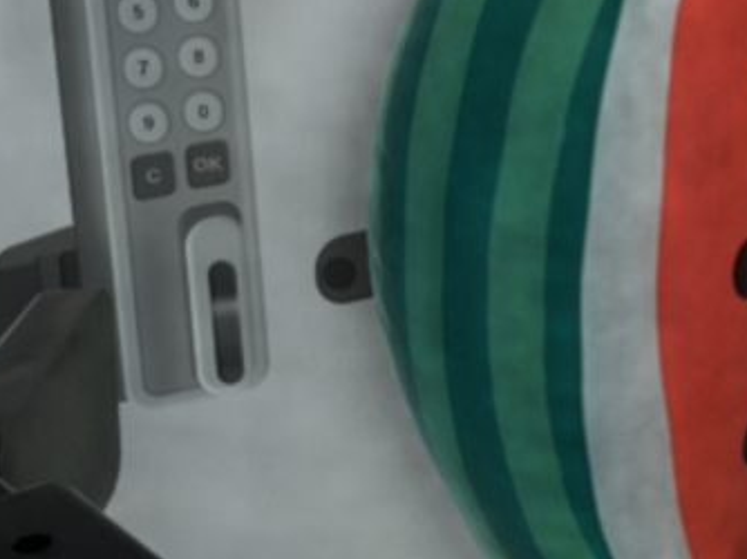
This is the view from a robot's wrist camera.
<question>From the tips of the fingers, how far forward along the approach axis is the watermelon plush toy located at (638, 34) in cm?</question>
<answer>1.4 cm</answer>
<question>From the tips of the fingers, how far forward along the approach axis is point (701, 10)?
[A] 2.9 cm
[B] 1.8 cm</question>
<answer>[B] 1.8 cm</answer>
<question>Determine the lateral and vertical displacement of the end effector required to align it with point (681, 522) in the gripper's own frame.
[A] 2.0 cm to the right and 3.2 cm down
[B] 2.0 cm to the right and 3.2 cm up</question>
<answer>[A] 2.0 cm to the right and 3.2 cm down</answer>
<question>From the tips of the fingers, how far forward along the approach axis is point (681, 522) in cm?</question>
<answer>1.7 cm</answer>
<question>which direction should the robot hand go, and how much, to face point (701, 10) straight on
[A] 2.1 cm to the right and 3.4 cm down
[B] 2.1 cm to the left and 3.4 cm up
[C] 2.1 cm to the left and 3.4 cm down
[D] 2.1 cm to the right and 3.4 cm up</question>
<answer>[D] 2.1 cm to the right and 3.4 cm up</answer>
